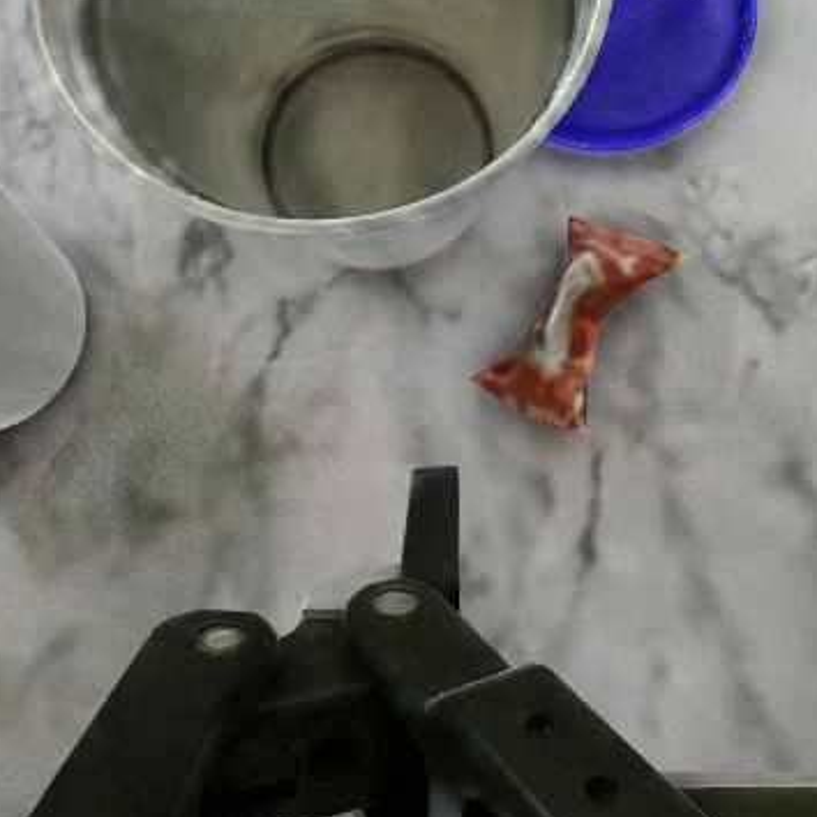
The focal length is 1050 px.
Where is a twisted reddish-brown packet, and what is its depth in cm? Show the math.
Position in the image: (555, 365)
Opposite edges: (524, 412), (627, 235)
Span in the image = √((627 − 524)² + (412 − 235)²) = 205 px
Actual span ≈ 5.5 cm
Distance = focal length × actual span / span in the image = 1050 × 5.5 / 205 = 28.2 cm
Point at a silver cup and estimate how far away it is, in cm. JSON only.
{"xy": [261, 35], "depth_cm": 26.7}
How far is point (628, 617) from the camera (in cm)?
27.6
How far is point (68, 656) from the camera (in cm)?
27.3
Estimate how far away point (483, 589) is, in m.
0.277
